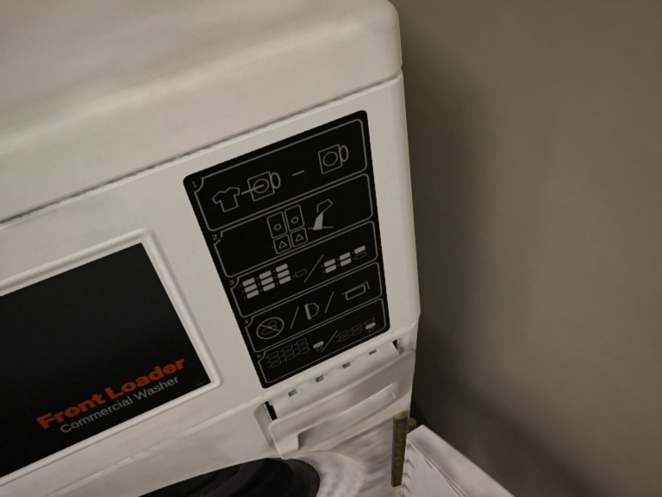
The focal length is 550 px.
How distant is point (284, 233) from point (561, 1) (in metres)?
0.262

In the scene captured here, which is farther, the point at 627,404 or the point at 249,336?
the point at 627,404

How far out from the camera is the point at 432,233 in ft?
2.518

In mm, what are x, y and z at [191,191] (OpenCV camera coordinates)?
(-75, -31, 299)

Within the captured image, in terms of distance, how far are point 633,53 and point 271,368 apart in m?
0.328

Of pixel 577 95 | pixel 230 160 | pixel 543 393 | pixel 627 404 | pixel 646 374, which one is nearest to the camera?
pixel 230 160

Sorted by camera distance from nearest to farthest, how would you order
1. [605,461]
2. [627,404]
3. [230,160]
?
[230,160] → [627,404] → [605,461]

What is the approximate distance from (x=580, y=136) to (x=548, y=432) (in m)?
0.418

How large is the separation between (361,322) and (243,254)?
0.414 ft

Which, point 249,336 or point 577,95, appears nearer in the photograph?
point 249,336

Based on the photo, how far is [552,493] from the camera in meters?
0.758

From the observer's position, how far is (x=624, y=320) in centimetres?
47.8

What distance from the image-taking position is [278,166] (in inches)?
12.34

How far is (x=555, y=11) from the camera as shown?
407 millimetres

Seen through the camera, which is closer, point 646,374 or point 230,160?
point 230,160

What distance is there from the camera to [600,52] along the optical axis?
386 mm

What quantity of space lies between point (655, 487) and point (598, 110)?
1.229ft

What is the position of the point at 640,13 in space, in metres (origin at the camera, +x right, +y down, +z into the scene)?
(0.193, -0.147, 0.346)

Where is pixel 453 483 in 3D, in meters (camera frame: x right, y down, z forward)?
(0.116, 0.222, 0.524)

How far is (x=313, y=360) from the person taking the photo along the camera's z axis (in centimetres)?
42.6

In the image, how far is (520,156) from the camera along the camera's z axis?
1.695 feet

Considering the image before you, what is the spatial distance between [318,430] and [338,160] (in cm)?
28.2

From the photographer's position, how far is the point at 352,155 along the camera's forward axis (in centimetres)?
33.0
